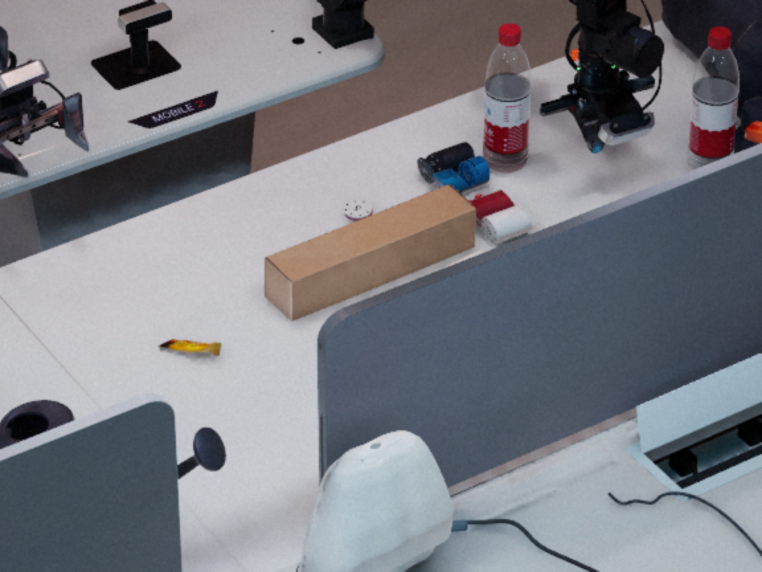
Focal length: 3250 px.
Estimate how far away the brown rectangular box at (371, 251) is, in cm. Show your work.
Physical span ≈ 30.7 cm
Endpoints: (264, 294), (475, 210)
Span in the image = √((475 - 264)² + (294 - 210)²) = 227 px
Distance from the camera = focal length × physical span / span in the image = 3250 × 30.7 / 227 = 439.5 cm
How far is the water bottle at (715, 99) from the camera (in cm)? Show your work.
Physical span ≈ 6.2 cm
Endpoints: (691, 97), (738, 101)
Span in the image = √((738 - 691)² + (101 - 97)²) = 47 px
Distance from the camera = focal length × physical span / span in the image = 3250 × 6.2 / 47 = 428.7 cm
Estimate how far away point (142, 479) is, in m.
3.64
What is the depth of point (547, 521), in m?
3.93
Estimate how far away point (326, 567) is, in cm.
371.3
